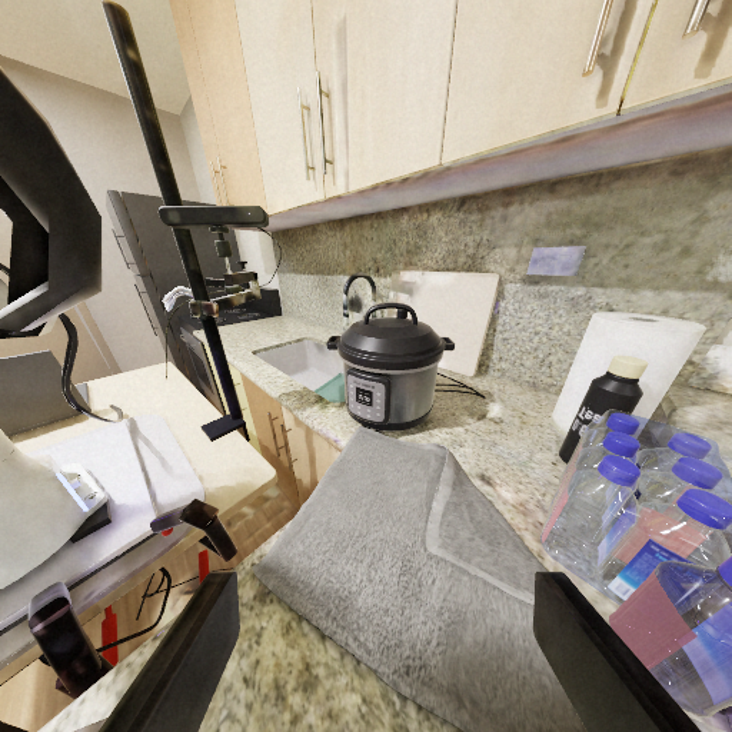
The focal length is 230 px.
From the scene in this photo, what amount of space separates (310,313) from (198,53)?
121.7 cm

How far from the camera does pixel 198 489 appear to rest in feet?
1.411

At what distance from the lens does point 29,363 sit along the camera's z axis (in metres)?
0.536

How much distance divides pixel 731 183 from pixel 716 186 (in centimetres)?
1.6

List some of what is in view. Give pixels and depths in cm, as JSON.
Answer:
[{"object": "cooker lid", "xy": [371, 339], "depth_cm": 49.8}, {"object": "cabinet door", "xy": [393, 90], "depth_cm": 51.3}, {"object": "pressure cooker", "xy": [372, 409], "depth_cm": 52.9}]

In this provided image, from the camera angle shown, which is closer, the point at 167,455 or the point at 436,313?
the point at 167,455

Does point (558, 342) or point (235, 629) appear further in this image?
point (558, 342)

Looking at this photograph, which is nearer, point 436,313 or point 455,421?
point 455,421

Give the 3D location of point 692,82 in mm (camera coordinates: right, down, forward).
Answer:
(405, -352, 282)

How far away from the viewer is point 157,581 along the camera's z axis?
981 millimetres

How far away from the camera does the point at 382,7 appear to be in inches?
18.88

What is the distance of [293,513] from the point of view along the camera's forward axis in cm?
123.9

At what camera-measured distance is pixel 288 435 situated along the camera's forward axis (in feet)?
2.964

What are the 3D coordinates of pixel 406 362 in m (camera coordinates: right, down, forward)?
(0.085, -0.007, 0.473)

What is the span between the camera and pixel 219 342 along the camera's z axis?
52.7 cm

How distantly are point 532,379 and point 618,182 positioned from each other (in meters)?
0.532

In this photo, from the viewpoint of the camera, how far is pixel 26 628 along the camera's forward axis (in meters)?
0.268

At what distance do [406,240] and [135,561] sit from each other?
43.80 inches
